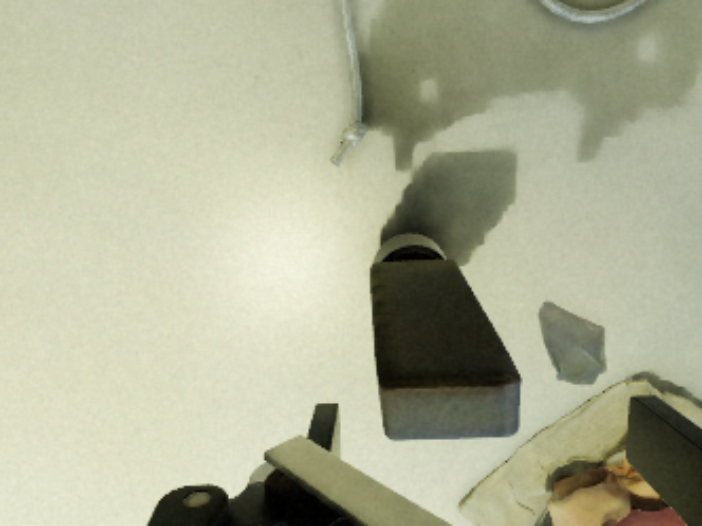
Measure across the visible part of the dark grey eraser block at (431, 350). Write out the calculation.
Physical size ~ 4.8 cm
Edge pixels: (374, 354), (505, 345)
Size in the image = sqrt((505 - 374)**2 + (354 - 345)**2) = 131 px
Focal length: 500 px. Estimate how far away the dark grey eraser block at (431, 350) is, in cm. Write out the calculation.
Distance from the camera = focal length * physical size / size in the image = 500 * 4.8 / 131 = 18.3 cm
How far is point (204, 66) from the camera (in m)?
0.27
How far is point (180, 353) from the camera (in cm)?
33.5
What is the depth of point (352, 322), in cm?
32.7
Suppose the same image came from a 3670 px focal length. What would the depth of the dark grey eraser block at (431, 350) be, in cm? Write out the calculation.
Distance from the camera = focal length * physical size / size in the image = 3670 * 4.8 / 131 = 134.5 cm
